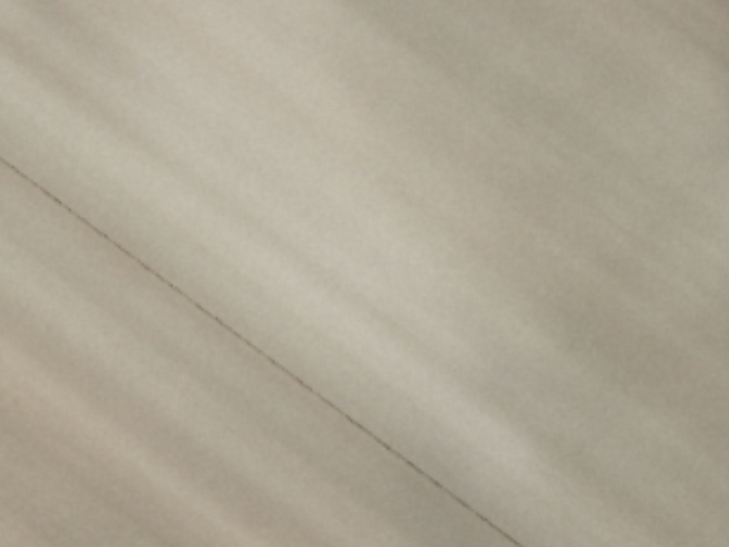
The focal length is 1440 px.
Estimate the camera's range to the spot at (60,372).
Its depth is about 9.5 inches.
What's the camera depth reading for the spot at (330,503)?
It's 9.2 inches away.
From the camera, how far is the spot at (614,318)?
Close to 8.2 inches.
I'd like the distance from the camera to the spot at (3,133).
Somewhere near 9.1 inches.
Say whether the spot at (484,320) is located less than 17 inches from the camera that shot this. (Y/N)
Y.
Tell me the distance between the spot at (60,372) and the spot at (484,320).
Around 3.0 inches, point to point.
